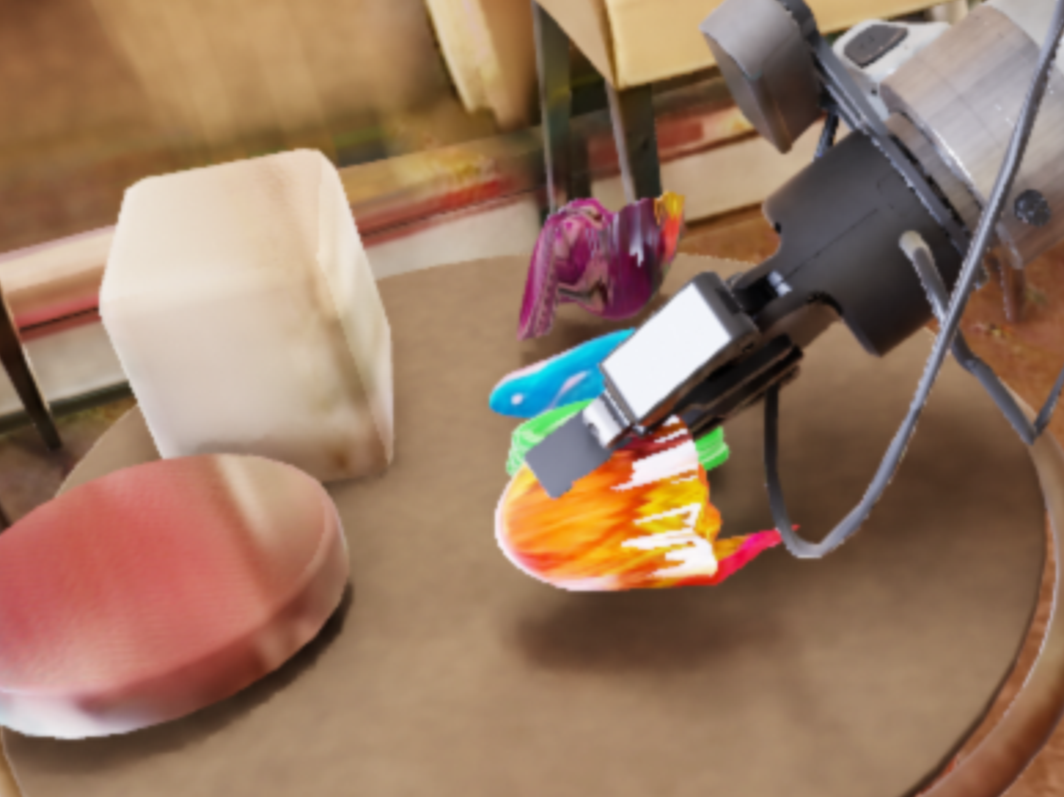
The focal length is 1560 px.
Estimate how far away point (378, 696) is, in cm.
60.2
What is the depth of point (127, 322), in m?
0.658
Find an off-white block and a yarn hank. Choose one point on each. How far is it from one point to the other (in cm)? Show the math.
Off-white block: at (213, 353), depth ≈ 67.3 cm
Yarn hank: at (655, 498), depth ≈ 56.8 cm
Gap in the image plane ≈ 19.9 cm
Depth gap = 67.3 - 56.8 = 10.5 cm
Distance = √(gap in the image plane² + depth gap²) = √(19.9² + 10.5²) = 22.5 cm
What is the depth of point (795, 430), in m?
0.731
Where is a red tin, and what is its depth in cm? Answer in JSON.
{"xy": [237, 584], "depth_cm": 60.8}
